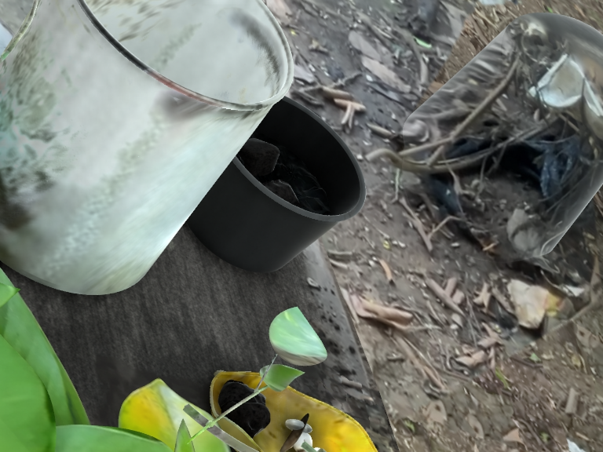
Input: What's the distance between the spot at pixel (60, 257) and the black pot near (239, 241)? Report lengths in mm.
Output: Approximately 183 millimetres
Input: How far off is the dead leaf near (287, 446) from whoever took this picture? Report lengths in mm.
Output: Approximately 1100 millimetres
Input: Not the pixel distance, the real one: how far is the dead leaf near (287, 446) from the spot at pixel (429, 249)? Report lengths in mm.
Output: Approximately 1753 millimetres
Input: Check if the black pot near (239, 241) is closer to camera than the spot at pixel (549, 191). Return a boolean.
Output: True
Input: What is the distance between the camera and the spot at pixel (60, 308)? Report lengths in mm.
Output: Approximately 1069 millimetres
